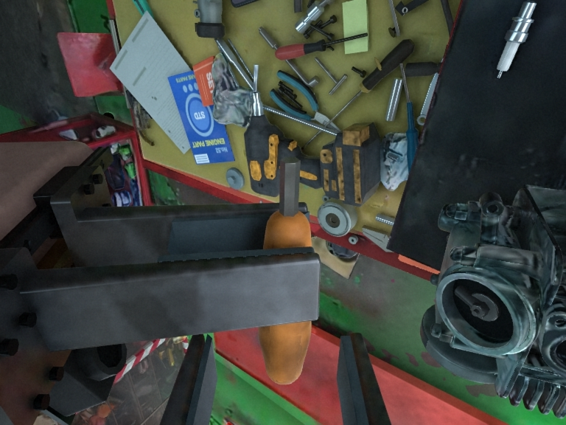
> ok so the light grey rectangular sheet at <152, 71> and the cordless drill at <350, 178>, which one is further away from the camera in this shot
light grey rectangular sheet
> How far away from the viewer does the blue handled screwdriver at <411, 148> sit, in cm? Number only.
56.3
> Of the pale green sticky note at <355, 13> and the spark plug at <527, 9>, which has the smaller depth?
spark plug
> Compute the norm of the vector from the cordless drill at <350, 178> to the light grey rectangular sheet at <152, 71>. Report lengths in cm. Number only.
55.8
